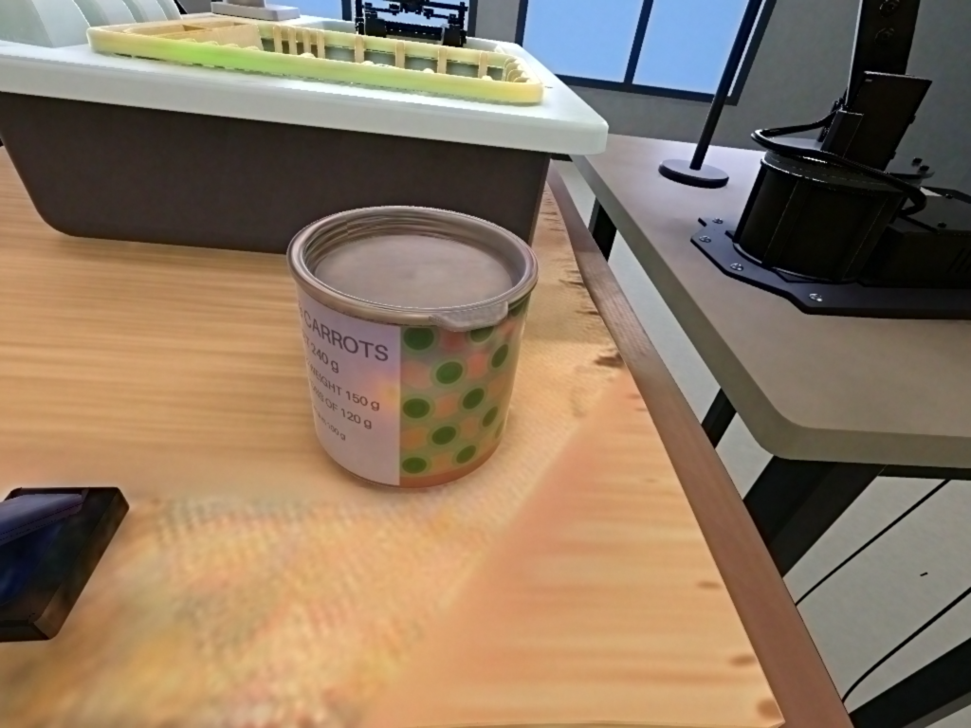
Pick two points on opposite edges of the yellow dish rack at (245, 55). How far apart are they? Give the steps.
Real size: about 18.2 cm
Edges: (92, 27), (540, 80)
Size in the image = sqrt((540 - 92)^2 + (80 - 27)^2) = 451 px
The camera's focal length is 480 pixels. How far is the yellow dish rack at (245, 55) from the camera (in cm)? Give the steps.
Depth = focal length * real size / size in the image = 480 * 18.2 / 451 = 19.4 cm
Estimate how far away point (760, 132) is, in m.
0.327
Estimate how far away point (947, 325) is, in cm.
31.5
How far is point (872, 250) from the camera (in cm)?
33.6
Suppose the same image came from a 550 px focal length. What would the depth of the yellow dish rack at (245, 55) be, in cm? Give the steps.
Depth = focal length * real size / size in the image = 550 * 18.2 / 451 = 22.2 cm
